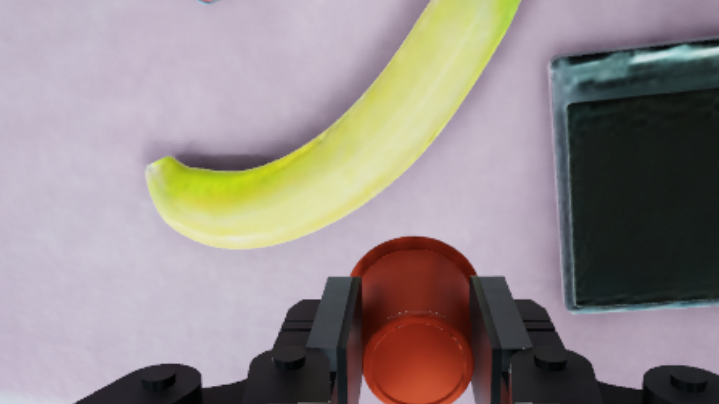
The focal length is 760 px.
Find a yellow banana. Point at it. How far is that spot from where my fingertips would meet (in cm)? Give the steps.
Where the fingertips would meet: pixel (416, 334), depth: about 15.2 cm
Yellow banana: pixel (441, 50), depth: about 29.7 cm
Ahead = object depth - fingertip depth = 29.7 - 15.2 = 14.5 cm
Right of the fingertips: about 1.7 cm
Down from the fingertips: about -8.0 cm
Straight-line distance = sqrt(ahead^2 + right^2 + down^2) = sqrt(14.5^2 + 1.7^2 + (-8.0)^2) = 16.6 cm
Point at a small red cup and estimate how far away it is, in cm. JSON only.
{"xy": [406, 325], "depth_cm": 14.2}
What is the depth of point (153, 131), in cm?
35.0
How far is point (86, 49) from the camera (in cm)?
34.0
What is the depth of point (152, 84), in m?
0.343
